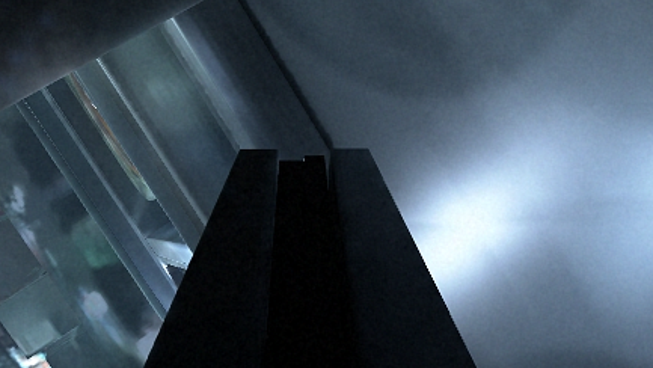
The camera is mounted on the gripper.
Prompt: is the surface at (211,29) behind the surface at (136,17) depth-wise
Return a boolean.
Response: True

Prompt: is the surface at (502,364) behind the surface at (563,306) depth-wise
Return a boolean.
Response: True

Prompt: is the surface at (284,181) behind the surface at (468,318) depth-wise
Return a boolean.
Response: False

Prompt: Quick check: how far is the surface at (502,364) from the surface at (468,318)? Use a full sentence.
Response: The surface at (468,318) lies at a distance from the surface at (502,364) of about 3.8 cm.

Prompt: Say the depth of the surface at (258,181). Use a full sentence.
Response: The surface at (258,181) appears at a camera distance of 6.2 cm.

